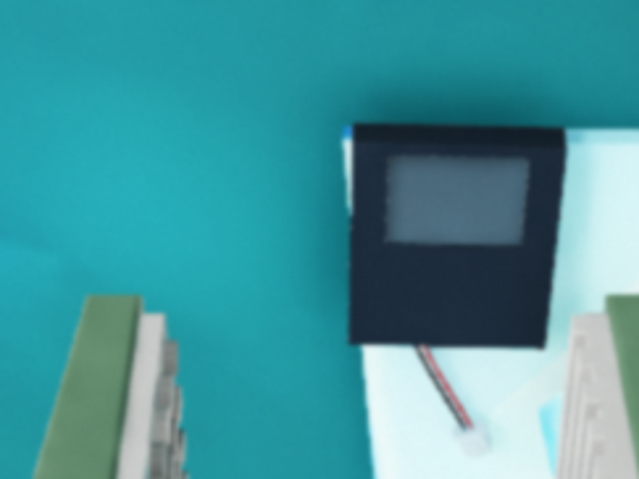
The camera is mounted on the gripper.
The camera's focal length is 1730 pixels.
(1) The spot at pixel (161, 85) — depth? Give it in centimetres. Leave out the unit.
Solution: 20.3
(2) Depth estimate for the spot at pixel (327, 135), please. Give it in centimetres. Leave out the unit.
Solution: 20.6
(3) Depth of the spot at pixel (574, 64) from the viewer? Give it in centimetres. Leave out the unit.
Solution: 19.9
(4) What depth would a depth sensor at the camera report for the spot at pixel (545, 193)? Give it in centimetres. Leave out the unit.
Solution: 20.0
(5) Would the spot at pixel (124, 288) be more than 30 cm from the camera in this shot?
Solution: nope
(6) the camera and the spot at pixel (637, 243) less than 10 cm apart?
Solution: nope
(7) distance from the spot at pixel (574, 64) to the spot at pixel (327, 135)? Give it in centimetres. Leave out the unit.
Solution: 3.0
